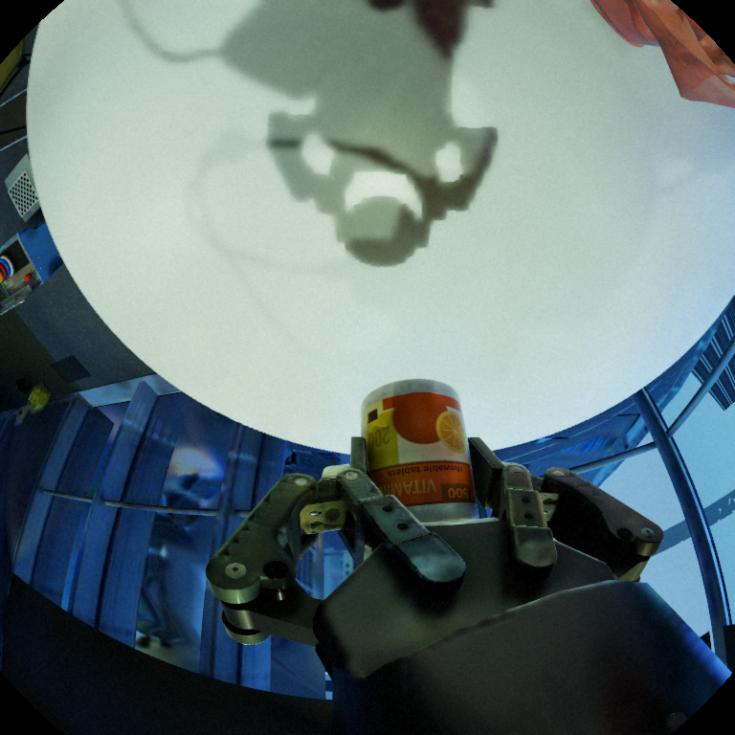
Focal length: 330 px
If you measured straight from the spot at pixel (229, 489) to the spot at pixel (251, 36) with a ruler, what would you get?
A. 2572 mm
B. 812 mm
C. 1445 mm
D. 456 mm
C
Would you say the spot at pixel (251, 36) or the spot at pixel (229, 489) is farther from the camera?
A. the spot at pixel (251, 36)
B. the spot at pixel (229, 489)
B
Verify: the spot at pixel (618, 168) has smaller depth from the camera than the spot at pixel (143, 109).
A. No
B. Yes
A
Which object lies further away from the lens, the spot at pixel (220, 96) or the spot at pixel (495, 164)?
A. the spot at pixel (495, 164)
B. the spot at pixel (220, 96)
A
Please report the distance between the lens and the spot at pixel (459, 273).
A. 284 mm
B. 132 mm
A
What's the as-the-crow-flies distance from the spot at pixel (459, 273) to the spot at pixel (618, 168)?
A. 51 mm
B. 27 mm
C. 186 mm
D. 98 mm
C
